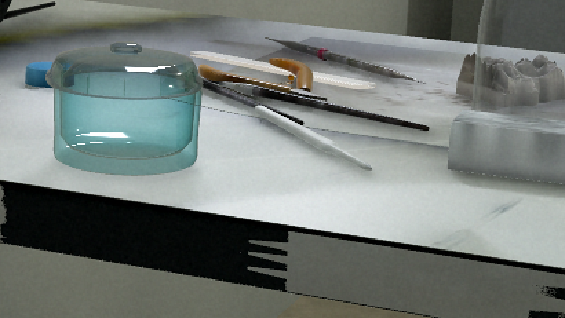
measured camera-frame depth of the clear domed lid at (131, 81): 76.2 cm.
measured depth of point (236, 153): 83.6 cm.
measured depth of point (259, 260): 71.6 cm.
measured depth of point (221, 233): 71.9 cm.
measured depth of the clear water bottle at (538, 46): 83.8 cm.
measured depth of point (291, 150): 85.0 cm.
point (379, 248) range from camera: 79.0 cm.
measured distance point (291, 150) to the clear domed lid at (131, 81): 12.1 cm.
